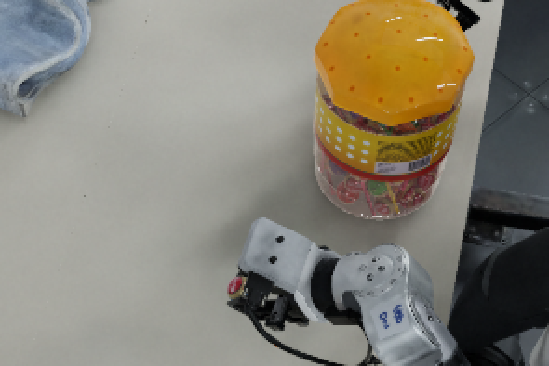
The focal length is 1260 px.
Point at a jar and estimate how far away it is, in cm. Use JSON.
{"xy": [350, 143], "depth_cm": 124.4}
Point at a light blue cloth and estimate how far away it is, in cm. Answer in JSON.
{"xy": [43, 34], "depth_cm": 146.9}
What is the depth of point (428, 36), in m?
1.191
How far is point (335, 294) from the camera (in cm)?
107.4
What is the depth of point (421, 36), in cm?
118.9
